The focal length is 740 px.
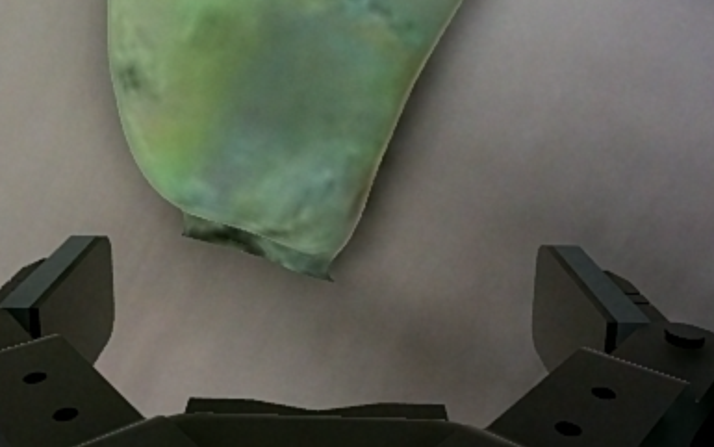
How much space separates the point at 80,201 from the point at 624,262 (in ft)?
0.525

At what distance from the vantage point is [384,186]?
0.703 ft

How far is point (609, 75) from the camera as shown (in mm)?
207

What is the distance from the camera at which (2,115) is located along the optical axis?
201mm

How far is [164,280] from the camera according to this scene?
220mm

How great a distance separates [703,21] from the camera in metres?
0.204

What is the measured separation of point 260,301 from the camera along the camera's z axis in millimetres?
224

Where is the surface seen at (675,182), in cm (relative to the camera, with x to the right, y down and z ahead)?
(9.1, -1.2, 21.8)

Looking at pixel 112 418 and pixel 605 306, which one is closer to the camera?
pixel 112 418

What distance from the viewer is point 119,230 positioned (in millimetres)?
214

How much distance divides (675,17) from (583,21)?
0.082 feet

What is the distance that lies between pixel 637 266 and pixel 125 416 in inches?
7.26

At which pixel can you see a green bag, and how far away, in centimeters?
(271,47), 18.0 centimeters

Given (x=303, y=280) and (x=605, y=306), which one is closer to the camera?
(x=605, y=306)

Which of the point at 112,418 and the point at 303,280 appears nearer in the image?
the point at 112,418

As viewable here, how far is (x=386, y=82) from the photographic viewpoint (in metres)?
0.189

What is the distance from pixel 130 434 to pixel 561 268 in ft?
0.293

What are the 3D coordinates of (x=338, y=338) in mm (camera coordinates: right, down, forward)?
(-6, 34, 229)
